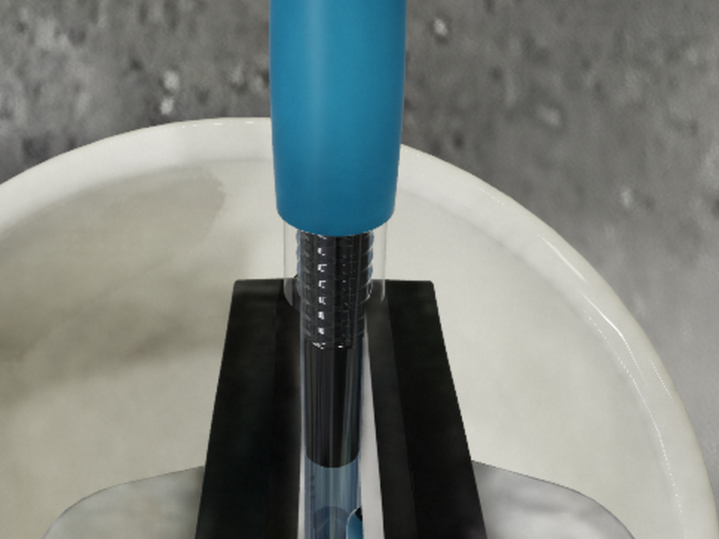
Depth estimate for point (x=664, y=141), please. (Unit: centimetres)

18.9 centimetres from the camera.

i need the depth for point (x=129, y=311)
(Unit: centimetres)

Maybe 16.7 centimetres.

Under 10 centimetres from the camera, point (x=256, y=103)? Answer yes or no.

No.

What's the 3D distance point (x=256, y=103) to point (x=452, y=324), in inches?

Straight line: 2.4 inches.

